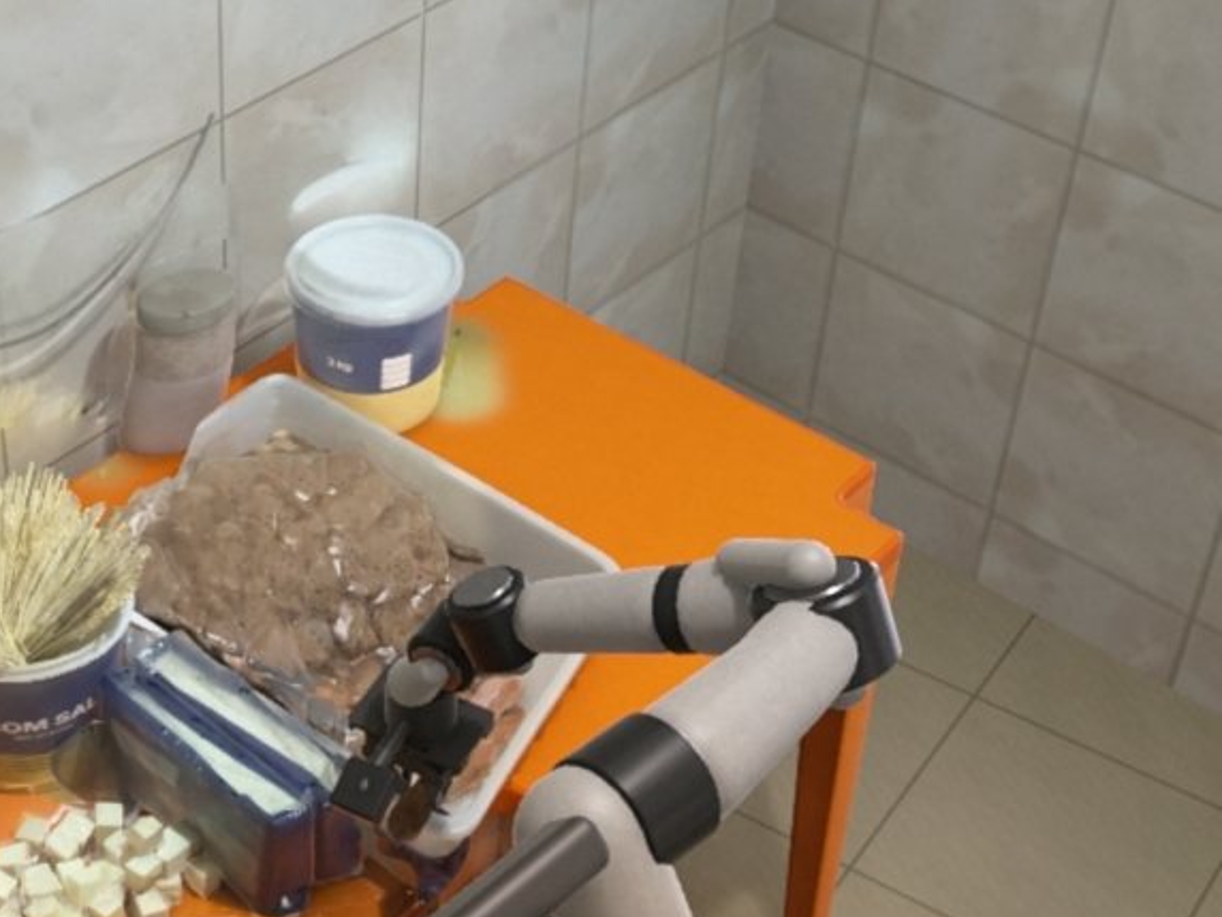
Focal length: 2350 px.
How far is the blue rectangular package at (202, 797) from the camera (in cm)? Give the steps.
Actual span ≈ 23.9 cm
Edges: (90, 720), (313, 874)
Span in pixels = √((313 - 90)² + (874 - 720)²) = 271 px
Distance from the camera = focal length × actual span / span in pixels = 2350 × 23.9 / 271 = 207.3 cm
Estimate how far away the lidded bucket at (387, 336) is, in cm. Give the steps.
Actual span ≈ 17.0 cm
Edges: (292, 302), (448, 335)
Span in pixels = √((448 - 292)² + (335 - 302)²) = 159 px
Distance from the camera = focal length × actual span / span in pixels = 2350 × 17.0 / 159 = 251.3 cm
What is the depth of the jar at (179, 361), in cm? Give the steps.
Actual span ≈ 19.9 cm
Edges: (166, 454), (193, 267)
Span in pixels = √((193 - 166)² + (454 - 267)²) = 189 px
Distance from the camera = focal length × actual span / span in pixels = 2350 × 19.9 / 189 = 247.4 cm
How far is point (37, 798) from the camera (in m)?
2.053
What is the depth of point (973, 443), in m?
3.288
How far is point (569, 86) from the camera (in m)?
2.866
